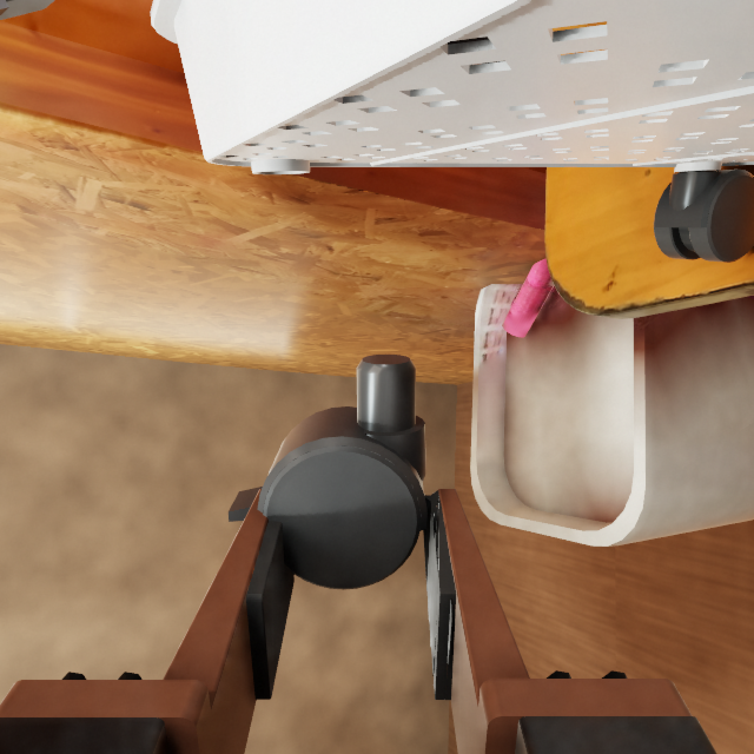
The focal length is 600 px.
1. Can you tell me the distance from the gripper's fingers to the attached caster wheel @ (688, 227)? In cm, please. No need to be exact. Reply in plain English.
19cm in a straight line.
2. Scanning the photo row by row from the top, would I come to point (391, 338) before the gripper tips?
Yes.
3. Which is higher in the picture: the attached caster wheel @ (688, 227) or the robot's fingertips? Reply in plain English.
In the picture, the attached caster wheel @ (688, 227) appears higher than the robot's fingertips.
